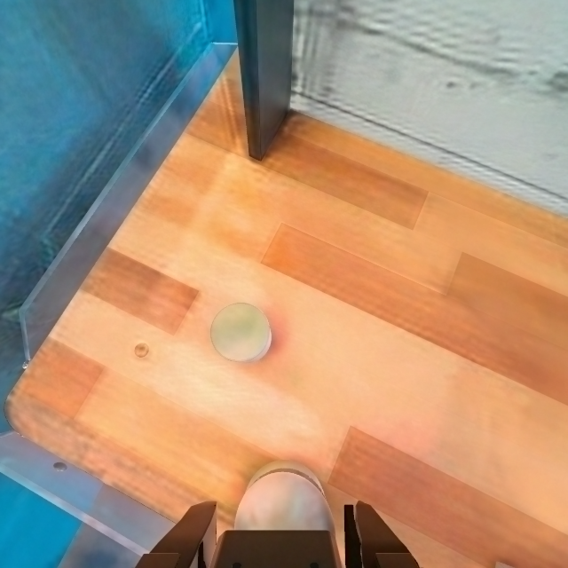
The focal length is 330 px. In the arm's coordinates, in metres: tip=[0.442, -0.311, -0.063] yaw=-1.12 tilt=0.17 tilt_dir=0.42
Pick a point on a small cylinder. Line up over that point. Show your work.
Small cylinder: at (243, 329)
Going straight down, the gripper lands at: (279, 506)
Gap right in the picture ≈ -0.017 m
Gap up in the picture ≈ 0.082 m
Picture right, in the arm's axes = (cos(yaw), sin(yaw)) = (cos(-1.12), sin(-1.12)) = (0.436, -0.900)
Picture up, in the arm's axes = (-sin(yaw), cos(yaw)) = (0.900, 0.436)
Move = gap right × picture right + gap up × picture up = -0.017 × (0.436, -0.900) + 0.082 × (0.900, 0.436) = (0.066, 0.051) m
Target = tip + move = (0.442, -0.311) + (0.066, 0.051) = (0.508, -0.260) m
Length of the move = √(0.066² + 0.051²) = 0.083 m
Lined up before the move (within 0.02 m)? 0.083 ≥ 0.02, so no
